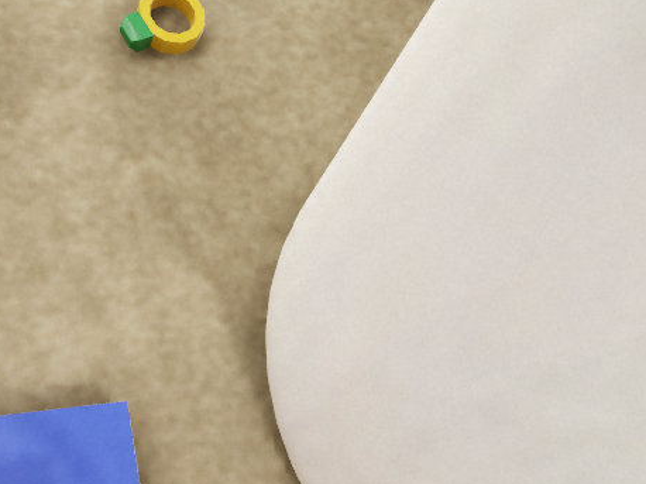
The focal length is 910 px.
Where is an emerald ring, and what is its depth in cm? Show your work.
Location: (136, 23)
Opposite edges: (125, 16), (204, 22)
Apparent size = sqrt((204 - 125)^2 + (22 - 16)^2) = 79 px
Physical size: about 3.1 cm
Depth = focal length * physical size / apparent size = 910 * 3.1 / 79 = 35.7 cm
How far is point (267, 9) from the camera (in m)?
0.375
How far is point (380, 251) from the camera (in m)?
0.215
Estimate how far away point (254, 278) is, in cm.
33.6
